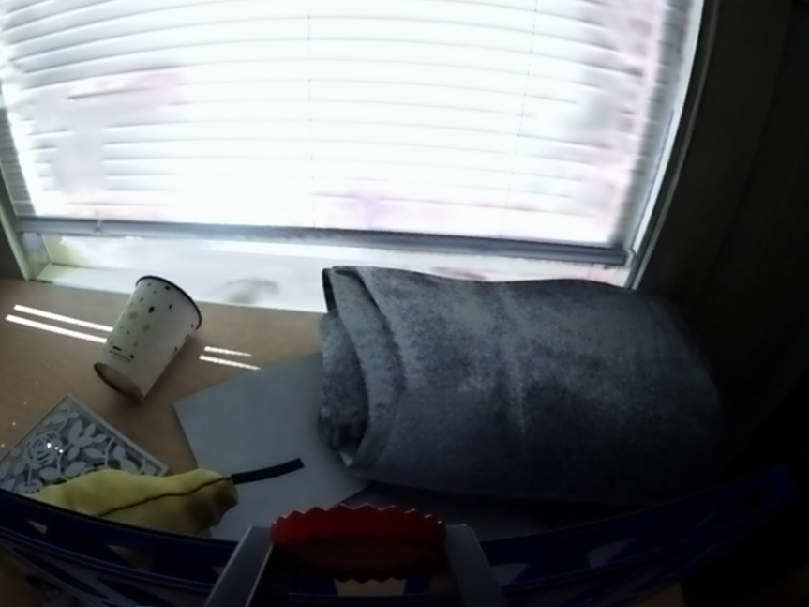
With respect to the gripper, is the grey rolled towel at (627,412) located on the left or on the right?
Right
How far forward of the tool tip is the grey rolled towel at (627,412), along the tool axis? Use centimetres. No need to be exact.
24 cm
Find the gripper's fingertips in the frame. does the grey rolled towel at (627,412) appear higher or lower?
Higher
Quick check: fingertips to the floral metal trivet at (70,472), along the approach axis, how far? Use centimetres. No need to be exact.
22 cm
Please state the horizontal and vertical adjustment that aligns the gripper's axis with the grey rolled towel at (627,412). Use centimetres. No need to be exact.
Right: 21 cm and down: 4 cm
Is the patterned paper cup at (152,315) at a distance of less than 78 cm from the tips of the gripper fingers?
Yes
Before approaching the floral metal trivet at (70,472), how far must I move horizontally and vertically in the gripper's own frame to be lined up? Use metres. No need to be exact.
Left: 0.24 m and down: 0.09 m
